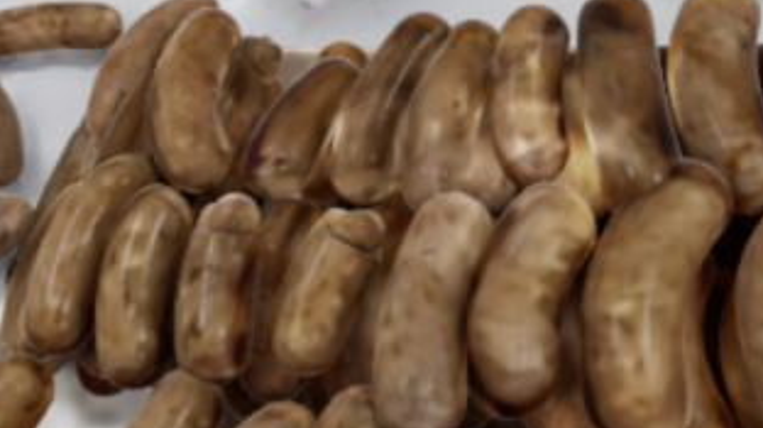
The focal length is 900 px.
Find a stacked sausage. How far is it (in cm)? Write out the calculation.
Position in the image: (546, 260)
Endpoints: (491, 416), (551, 183)
Span in pixels = √((551 − 491)² + (416 − 183)²) = 241 px
True span ≈ 8.7 cm
Distance from the camera = focal length × true span ÷ span in pixels = 900 × 8.7 ÷ 241 = 32.5 cm
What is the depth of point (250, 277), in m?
0.37
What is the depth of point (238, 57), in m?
0.46
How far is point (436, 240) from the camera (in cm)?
34.1
